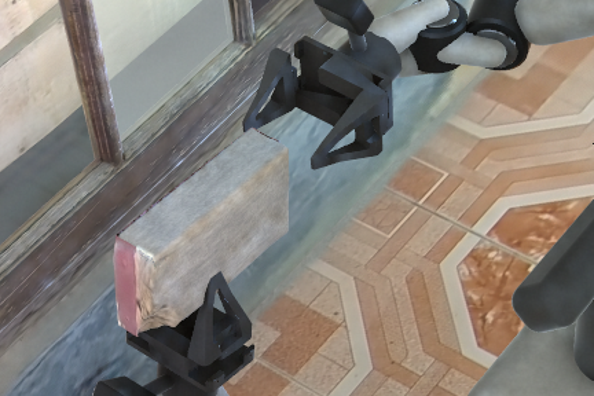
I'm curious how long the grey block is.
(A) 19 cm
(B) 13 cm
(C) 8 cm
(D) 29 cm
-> A
